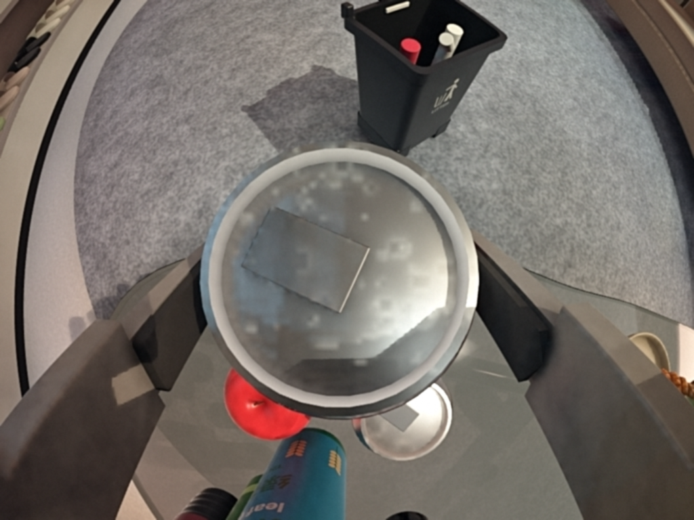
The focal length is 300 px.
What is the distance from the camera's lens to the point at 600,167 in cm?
71.2

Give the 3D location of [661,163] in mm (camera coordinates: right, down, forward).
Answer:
(1315, -403, 726)

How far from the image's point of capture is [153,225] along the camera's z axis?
2.248 ft

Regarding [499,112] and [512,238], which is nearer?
[512,238]

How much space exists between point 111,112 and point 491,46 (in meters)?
1.158

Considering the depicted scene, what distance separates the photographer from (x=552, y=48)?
2.634 feet

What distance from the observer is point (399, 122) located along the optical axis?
53.2 centimetres

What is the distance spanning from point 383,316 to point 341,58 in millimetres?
938

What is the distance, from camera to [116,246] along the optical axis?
67.7cm

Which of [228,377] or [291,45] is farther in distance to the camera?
[291,45]

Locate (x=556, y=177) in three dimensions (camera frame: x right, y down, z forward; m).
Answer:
(0.600, -0.236, 0.703)

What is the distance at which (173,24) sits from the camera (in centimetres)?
83.3

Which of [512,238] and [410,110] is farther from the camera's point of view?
[512,238]

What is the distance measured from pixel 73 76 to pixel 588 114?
7.045 ft

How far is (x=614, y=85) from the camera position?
786mm

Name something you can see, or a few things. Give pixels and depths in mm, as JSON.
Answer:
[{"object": "black bin", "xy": [415, 102], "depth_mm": 455}, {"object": "can", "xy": [341, 251], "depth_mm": 58}]

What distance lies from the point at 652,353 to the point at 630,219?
72.7cm

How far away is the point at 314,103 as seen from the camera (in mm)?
738
